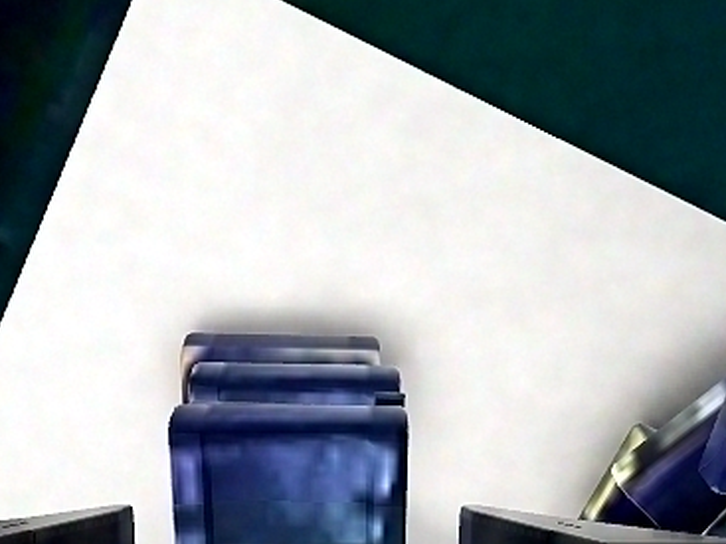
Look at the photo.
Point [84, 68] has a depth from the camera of 236 millimetres.
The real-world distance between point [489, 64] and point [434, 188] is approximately 30 millimetres.
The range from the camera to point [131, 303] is 249 millimetres.
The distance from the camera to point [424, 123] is 238 millimetres.
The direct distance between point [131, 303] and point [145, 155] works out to 36 millimetres.
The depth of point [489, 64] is 237 millimetres.
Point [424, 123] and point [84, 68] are 78 millimetres apart.
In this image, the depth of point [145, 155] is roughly 239 millimetres.
